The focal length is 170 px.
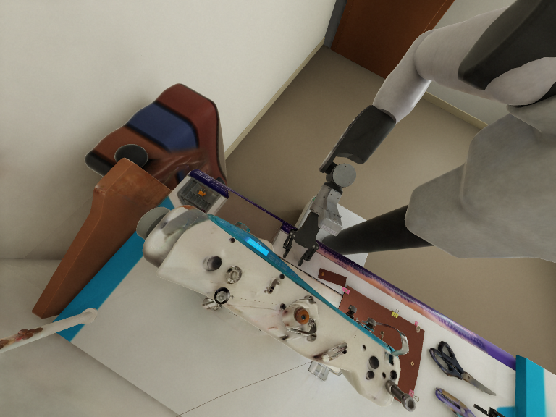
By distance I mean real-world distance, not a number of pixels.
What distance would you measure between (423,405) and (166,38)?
1373 millimetres

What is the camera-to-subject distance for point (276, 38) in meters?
1.183

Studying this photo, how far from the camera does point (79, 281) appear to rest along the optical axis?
0.413 meters

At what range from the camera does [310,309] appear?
28.1 centimetres

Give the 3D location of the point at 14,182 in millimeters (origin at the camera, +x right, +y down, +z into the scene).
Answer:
(-710, -69, 456)

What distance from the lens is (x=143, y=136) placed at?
507mm

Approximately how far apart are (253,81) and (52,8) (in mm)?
1019

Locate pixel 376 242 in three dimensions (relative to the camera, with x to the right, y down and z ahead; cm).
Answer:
(35.0, 12.2, 59.9)

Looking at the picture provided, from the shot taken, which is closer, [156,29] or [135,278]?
[135,278]

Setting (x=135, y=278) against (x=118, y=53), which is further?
(x=118, y=53)

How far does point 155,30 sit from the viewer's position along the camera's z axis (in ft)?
1.812

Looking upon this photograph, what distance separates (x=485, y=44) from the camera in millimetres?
186

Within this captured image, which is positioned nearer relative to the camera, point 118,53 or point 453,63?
point 453,63

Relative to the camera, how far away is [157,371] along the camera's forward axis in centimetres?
39.8

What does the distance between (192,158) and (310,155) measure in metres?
1.175

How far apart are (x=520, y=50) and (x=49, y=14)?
810 millimetres

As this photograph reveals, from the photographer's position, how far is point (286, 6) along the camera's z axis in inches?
43.17
